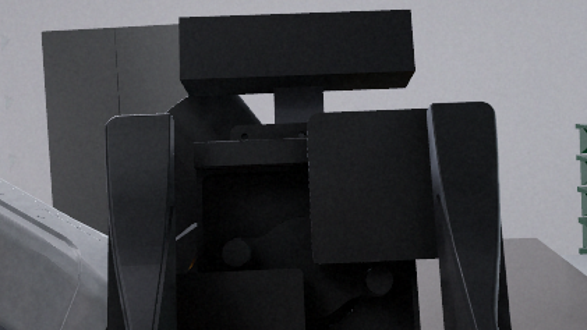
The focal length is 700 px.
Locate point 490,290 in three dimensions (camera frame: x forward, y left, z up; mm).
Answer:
(178, -50, -32)

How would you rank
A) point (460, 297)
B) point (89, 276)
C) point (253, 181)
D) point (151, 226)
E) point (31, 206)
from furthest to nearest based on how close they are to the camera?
point (31, 206) → point (89, 276) → point (253, 181) → point (151, 226) → point (460, 297)

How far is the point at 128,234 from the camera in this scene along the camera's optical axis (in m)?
0.201

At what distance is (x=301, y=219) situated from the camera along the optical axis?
0.797 feet

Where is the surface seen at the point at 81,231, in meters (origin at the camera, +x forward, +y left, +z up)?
(0.365, 0.109, -0.034)

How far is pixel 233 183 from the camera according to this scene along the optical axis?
0.250 m

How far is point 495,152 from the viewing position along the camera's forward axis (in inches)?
8.48

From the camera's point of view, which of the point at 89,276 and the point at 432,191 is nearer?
the point at 432,191

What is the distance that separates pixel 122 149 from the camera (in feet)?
0.715

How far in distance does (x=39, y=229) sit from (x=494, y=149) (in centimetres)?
23.6

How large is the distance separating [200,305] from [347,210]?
2.21 inches

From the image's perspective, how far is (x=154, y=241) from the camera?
19.8cm

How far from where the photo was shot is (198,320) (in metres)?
0.223

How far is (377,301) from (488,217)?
2.35 inches

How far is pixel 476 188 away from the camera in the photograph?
0.208 metres

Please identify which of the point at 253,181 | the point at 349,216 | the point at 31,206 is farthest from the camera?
the point at 31,206

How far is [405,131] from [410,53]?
4.7cm

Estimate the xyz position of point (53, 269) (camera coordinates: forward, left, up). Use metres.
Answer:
(0.336, 0.113, -0.049)

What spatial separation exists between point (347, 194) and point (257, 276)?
0.130ft

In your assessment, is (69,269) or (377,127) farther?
(69,269)

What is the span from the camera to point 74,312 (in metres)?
0.328
